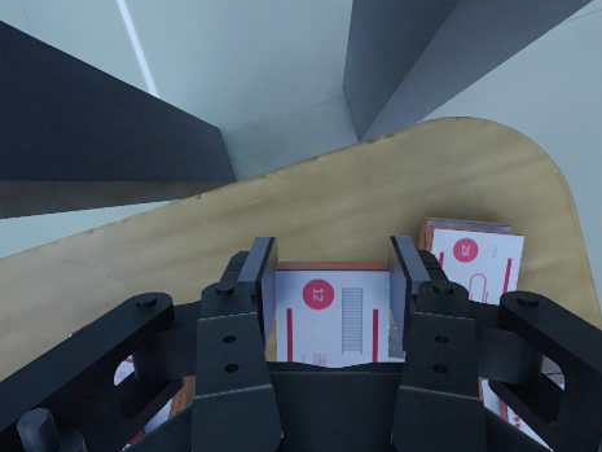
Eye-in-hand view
Sideways, where's the carton at (444, 222) compared to the fingertips, in centimetres? Round it. Just the number. Count left as positive. -5
Looking at this photo, what's the depth of the carton at (444, 222), in centimetres? Round it. Just the number. 21
